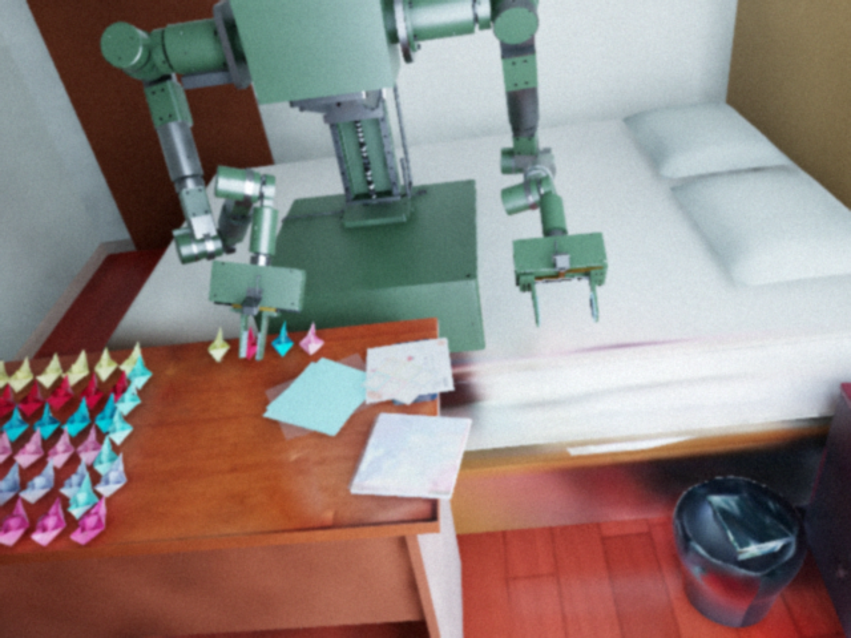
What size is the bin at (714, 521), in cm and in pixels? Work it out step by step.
True size ≈ 31.8 cm
Opposite edges: (690, 602), (772, 489)
Apparent size = √((772 − 690)² + (602 − 489)²) = 140 px
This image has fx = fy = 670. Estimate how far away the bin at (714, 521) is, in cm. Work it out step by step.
Depth = focal length × true size / apparent size = 670 × 31.8 / 140 = 152.2 cm
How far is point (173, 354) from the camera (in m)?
1.345
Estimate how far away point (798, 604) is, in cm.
151.4
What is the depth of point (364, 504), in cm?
96.6
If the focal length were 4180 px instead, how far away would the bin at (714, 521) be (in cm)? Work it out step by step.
Depth = focal length × true size / apparent size = 4180 × 31.8 / 140 = 949.5 cm
